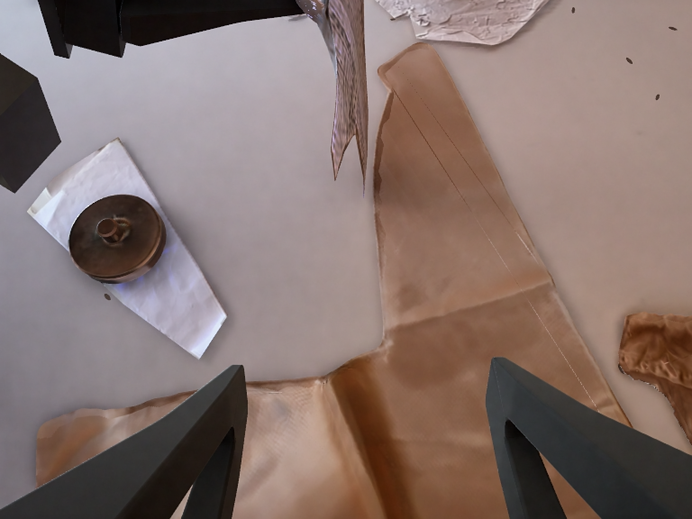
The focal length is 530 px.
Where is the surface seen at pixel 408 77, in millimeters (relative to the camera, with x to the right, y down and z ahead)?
(54, -158, 454)

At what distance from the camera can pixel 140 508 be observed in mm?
67

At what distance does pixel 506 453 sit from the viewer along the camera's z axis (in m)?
0.110

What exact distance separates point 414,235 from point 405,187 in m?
0.042

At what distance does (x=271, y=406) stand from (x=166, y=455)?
28.1 centimetres

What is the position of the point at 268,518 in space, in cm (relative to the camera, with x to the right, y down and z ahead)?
(-4.9, 16.3, 33.1)

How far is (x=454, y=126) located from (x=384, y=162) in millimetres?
68

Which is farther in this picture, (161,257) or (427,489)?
(161,257)

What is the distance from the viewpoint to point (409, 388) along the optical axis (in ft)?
1.177

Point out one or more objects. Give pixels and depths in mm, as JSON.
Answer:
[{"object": "dark metal weight", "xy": [98, 244], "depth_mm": 386}]

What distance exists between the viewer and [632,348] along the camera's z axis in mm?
367

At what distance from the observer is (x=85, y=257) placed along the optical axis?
38.2cm

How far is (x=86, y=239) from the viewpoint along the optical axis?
0.388m

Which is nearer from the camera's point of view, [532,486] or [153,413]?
[532,486]

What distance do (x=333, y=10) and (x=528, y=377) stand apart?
0.181 meters

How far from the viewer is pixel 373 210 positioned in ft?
1.339

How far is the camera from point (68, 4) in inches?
7.64

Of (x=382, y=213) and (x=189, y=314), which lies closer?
(x=189, y=314)
